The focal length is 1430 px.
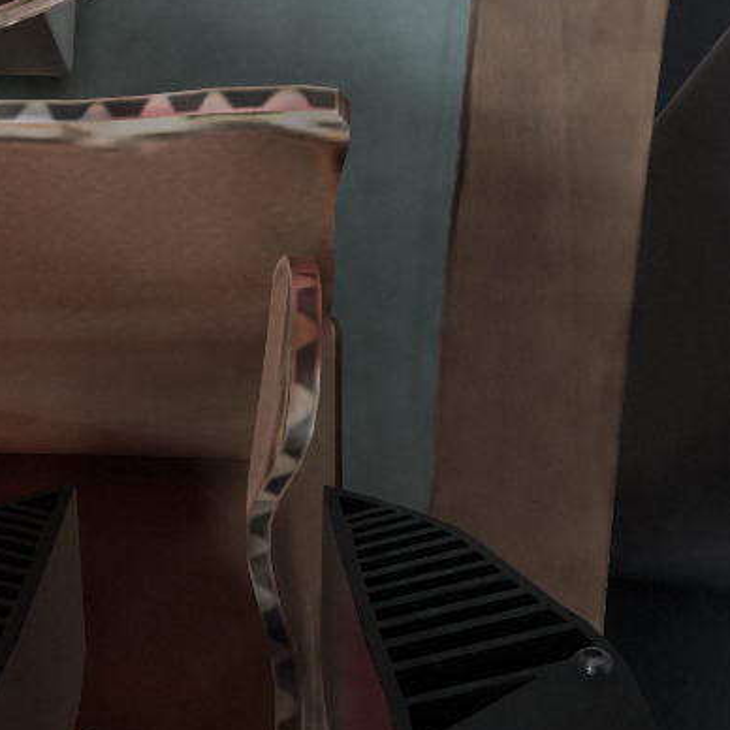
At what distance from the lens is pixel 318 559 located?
0.189 m

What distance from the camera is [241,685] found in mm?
326

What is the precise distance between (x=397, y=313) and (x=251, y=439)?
0.066 m

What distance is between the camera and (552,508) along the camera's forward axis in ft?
1.149

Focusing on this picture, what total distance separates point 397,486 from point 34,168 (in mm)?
197

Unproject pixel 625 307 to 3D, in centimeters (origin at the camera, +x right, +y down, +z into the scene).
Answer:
(6.4, -1.4, 36.2)

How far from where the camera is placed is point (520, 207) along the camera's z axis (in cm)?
36.5

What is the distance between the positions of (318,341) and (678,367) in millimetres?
326

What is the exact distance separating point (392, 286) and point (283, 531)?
194 millimetres

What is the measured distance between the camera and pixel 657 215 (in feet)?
1.699

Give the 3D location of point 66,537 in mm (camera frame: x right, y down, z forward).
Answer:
(-34, 20, 160)

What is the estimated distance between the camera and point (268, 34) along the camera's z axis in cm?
36.8

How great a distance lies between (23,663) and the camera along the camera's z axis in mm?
136

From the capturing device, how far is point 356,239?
35.9cm

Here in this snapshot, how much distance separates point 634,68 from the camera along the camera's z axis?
14.78 inches

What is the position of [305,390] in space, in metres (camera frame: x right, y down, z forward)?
(-0.006, 0.003, 0.151)

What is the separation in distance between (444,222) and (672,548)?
201 mm

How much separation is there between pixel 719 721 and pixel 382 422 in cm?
34.4
